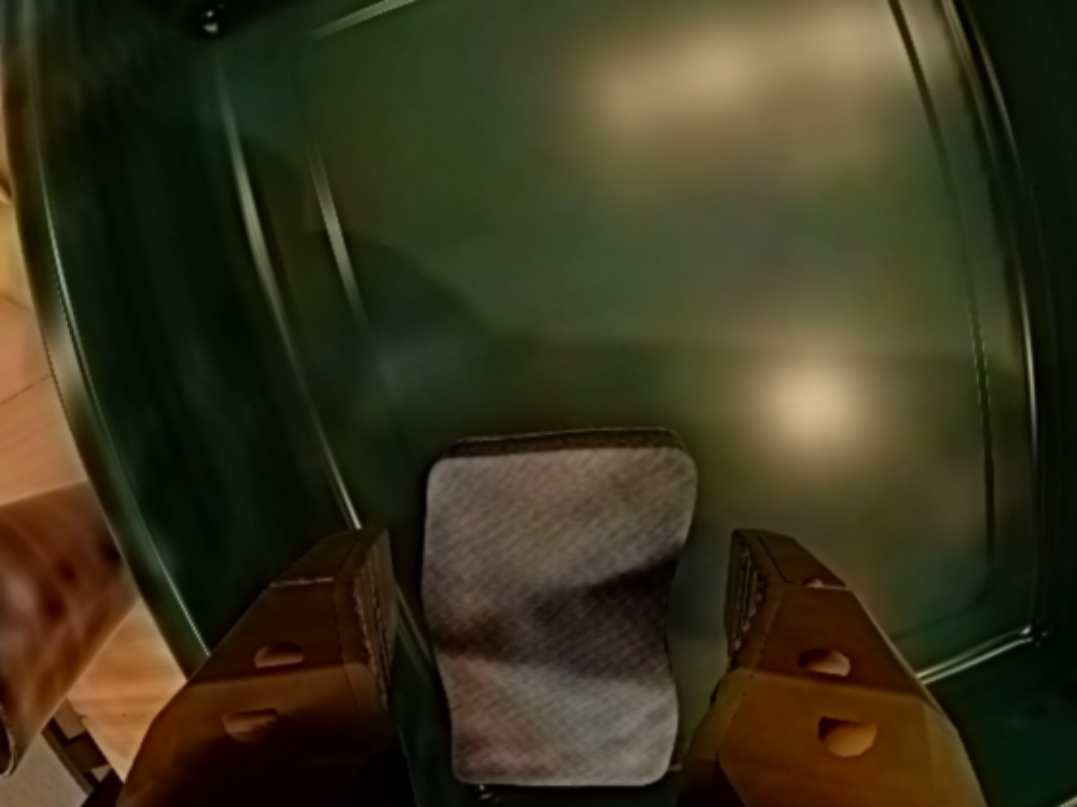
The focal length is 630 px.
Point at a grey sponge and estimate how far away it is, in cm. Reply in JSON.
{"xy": [512, 566], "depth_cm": 16.0}
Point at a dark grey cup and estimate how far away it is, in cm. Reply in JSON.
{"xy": [8, 657], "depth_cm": 10.3}
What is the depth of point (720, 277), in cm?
16.6
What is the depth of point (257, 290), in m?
0.164
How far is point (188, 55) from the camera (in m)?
0.139
